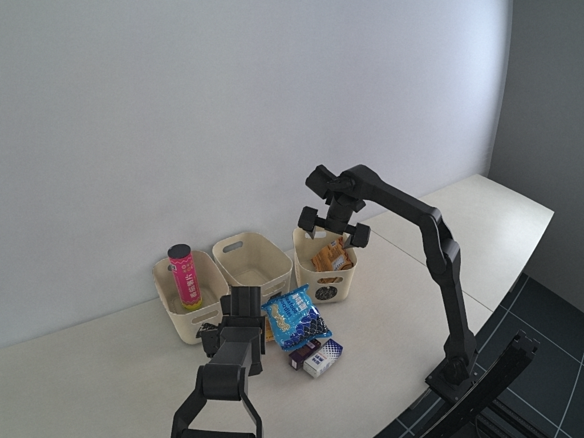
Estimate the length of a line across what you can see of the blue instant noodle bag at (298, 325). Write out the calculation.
True size ≈ 14.2 cm
Endpoints: (284, 294), (306, 343)
Size in the image = √((306 − 284)² + (343 − 294)²) = 54 px
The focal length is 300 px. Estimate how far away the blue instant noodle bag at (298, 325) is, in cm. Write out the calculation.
Distance = focal length × true size / size in the image = 300 × 14.2 / 54 = 78.9 cm
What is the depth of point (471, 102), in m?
1.573
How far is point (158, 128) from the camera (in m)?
0.695
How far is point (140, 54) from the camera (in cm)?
57.8
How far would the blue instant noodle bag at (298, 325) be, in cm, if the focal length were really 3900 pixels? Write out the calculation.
Distance = focal length × true size / size in the image = 3900 × 14.2 / 54 = 1025.6 cm
